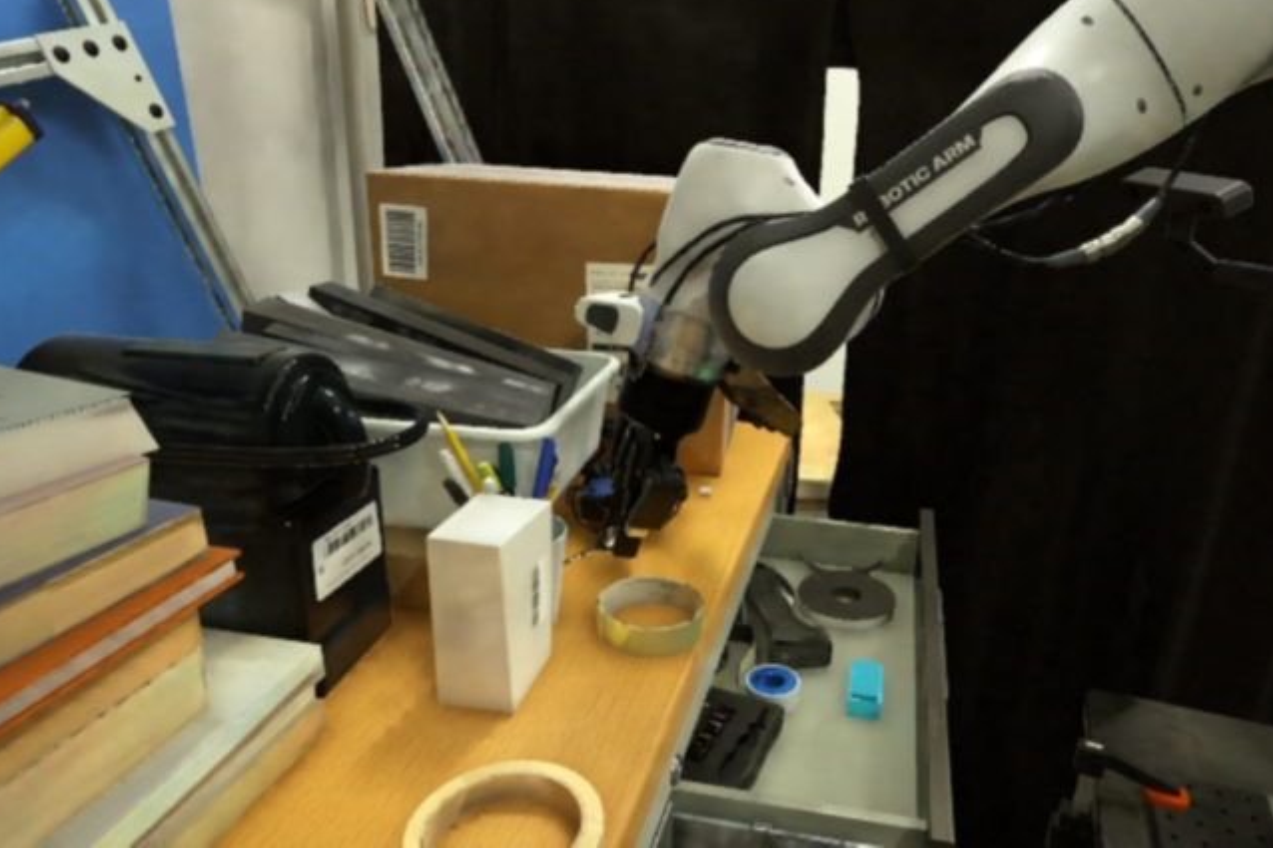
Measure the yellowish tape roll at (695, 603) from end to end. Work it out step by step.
True span ≈ 7.9 cm
Opposite edges: (599, 617), (703, 617)
Span in the image = 703 - 599 = 104 px
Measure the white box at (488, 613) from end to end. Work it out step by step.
True span ≈ 14.3 cm
Opposite edges: (488, 495), (488, 710)
Span in the image = 710 - 495 = 215 px
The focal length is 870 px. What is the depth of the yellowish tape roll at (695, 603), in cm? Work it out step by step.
Depth = focal length · true span / span in the image = 870 · 7.9 / 104 = 66.1 cm
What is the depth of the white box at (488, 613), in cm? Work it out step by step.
Depth = focal length · true span / span in the image = 870 · 14.3 / 215 = 57.9 cm
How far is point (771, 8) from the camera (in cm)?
125.1
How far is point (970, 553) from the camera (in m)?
1.496
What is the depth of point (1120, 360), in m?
1.285
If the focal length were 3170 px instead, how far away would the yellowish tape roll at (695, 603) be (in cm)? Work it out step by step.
Depth = focal length · true span / span in the image = 3170 · 7.9 / 104 = 240.8 cm
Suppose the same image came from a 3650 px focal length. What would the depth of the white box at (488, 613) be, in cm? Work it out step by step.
Depth = focal length · true span / span in the image = 3650 · 14.3 / 215 = 242.8 cm
